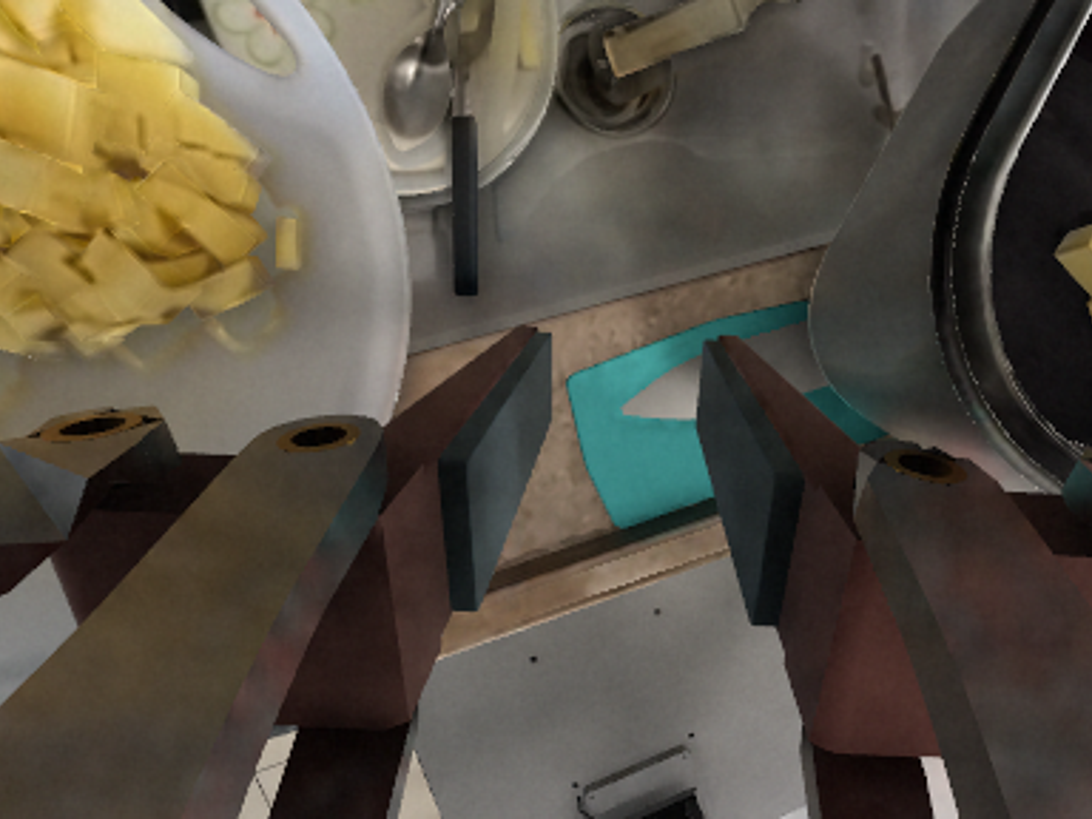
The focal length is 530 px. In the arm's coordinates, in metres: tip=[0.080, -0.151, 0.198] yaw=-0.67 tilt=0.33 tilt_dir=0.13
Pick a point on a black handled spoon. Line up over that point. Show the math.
Black handled spoon: pixel (408, 78)
Spot straight below the gripper: (559, 355)
Gap right in the image ≈ -0.082 m
Gap up in the image ≈ 0.155 m
Image right, in the arm's axes = (cos(yaw), sin(yaw)) = (cos(-0.67), sin(-0.67)) = (0.784, -0.621)
Image up, in the arm's axes = (-sin(yaw), cos(yaw)) = (0.621, 0.784)
Move = gap right · image right + gap up · image up = -0.082 · (0.784, -0.621) + 0.155 · (0.621, 0.784) = (0.032, 0.172) m
New position = tip + move = (0.080, -0.151) + (0.032, 0.172) = (0.112, 0.021) m
Distance to move = √(0.032² + 0.172²) = 0.175 m
Lined up before the move (within 0.02 m)? 0.175 ≥ 0.02, so no
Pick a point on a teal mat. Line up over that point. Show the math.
Teal mat: pixel (669, 473)
Spot straight below the gripper: (559, 355)
Gap right in the image ≈ 0.055 m
Gap up in the image ≈ -0.055 m
Image right, in the arm's axes = (cos(yaw), sin(yaw)) = (cos(-0.67), sin(-0.67)) = (0.784, -0.621)
Image up, in the arm's axes = (-sin(yaw), cos(yaw)) = (0.621, 0.784)
Move = gap right · image right + gap up · image up = 0.055 · (0.784, -0.621) + (-0.055) · (0.621, 0.784) = (0.009, -0.077) m
New position = tip + move = (0.080, -0.151) + (0.009, -0.077) = (0.089, -0.228) m
Distance to move = √(0.009² + (-0.077)²) = 0.078 m
Lined up before the move (within 0.02 m)? 0.078 ≥ 0.02, so no
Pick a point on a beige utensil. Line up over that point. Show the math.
Beige utensil: pixel (720, 18)
Spot straight below the gripper: (559, 355)
Gap right in the image ≈ 0.119 m
Gap up in the image ≈ 0.232 m
Image right, in the arm's axes = (cos(yaw), sin(yaw)) = (cos(-0.67), sin(-0.67)) = (0.784, -0.621)
Image up, in the arm's axes = (-sin(yaw), cos(yaw)) = (0.621, 0.784)
Move = gap right · image right + gap up · image up = 0.119 · (0.784, -0.621) + 0.232 · (0.621, 0.784) = (0.237, 0.108) m
New position = tip + move = (0.080, -0.151) + (0.237, 0.108) = (0.317, -0.043) m
Distance to move = √(0.237² + 0.108²) = 0.260 m
Lined up before the move (within 0.02 m)? 0.260 ≥ 0.02, so no
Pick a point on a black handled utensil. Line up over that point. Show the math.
Black handled utensil: pixel (476, 46)
Spot straight below the gripper: (559, 355)
Gap right in the image ≈ -0.043 m
Gap up in the image ≈ 0.174 m
Image right, in the arm's axes = (cos(yaw), sin(yaw)) = (cos(-0.67), sin(-0.67)) = (0.784, -0.621)
Image up, in the arm's axes = (-sin(yaw), cos(yaw)) = (0.621, 0.784)
Move = gap right · image right + gap up · image up = -0.043 · (0.784, -0.621) + 0.174 · (0.621, 0.784) = (0.074, 0.163) m
New position = tip + move = (0.080, -0.151) + (0.074, 0.163) = (0.154, 0.012) m
Distance to move = √(0.074² + 0.163²) = 0.179 m
Lined up before the move (within 0.02 m)? 0.179 ≥ 0.02, so no
